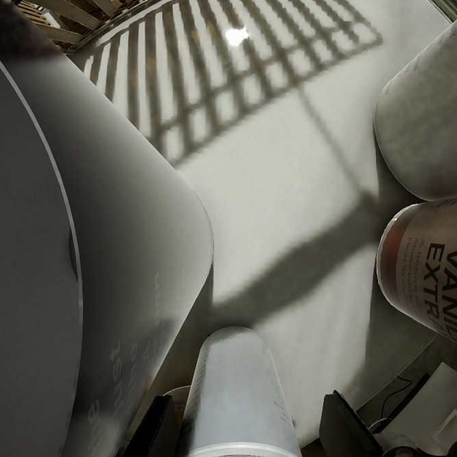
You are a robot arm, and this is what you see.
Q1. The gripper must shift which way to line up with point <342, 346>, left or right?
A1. right

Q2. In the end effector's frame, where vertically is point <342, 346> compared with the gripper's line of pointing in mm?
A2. up: 6

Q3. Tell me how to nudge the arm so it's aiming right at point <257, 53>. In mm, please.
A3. right: 7, up: 177

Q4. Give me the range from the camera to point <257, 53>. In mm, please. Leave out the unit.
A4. 126

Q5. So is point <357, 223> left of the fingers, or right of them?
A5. right

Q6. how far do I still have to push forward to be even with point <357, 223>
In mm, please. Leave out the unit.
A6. 48

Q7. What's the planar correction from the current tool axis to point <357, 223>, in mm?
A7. right: 61, up: 77

